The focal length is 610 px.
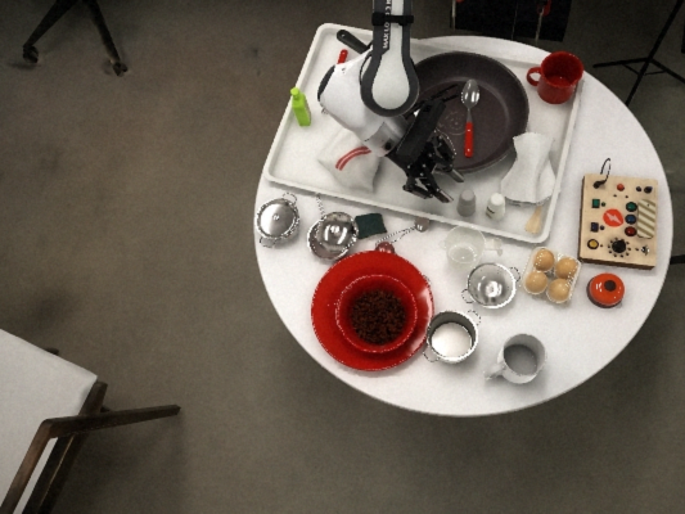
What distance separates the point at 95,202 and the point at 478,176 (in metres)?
1.596

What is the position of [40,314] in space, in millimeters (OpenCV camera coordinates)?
(-1091, 207, 2235)

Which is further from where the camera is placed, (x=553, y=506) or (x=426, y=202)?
(x=553, y=506)

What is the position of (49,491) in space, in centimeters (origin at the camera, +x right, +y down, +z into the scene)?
(-75.5, 60.5, 159.5)

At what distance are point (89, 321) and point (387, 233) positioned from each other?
1335mm

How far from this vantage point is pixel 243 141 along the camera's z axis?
7.733 feet

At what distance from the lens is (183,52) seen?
100.35 inches

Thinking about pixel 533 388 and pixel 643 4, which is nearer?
pixel 533 388

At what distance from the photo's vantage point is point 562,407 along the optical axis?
1865 millimetres

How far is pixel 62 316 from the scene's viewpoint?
7.279 feet

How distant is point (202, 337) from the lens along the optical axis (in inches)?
83.22

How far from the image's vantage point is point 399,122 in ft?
3.806

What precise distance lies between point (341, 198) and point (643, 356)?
1.134 m

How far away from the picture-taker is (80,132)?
2.485 metres

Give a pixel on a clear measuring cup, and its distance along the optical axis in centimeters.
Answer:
[460, 238], 130.1 centimeters

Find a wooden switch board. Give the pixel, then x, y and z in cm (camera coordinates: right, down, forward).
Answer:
(603, 229), at (53.9, -5.7, 126.2)

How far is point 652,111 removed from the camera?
215.2 cm

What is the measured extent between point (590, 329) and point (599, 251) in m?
0.161

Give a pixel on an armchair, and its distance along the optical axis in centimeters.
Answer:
[7, 419], 170.4 centimeters

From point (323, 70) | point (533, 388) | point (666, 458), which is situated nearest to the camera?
point (533, 388)

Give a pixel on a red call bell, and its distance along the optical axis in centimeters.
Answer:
(607, 291), 120.9 centimeters

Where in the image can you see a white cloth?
(531, 149)

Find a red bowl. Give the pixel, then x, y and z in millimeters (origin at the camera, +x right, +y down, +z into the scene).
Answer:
[351, 333], at (19, 157, 1258)
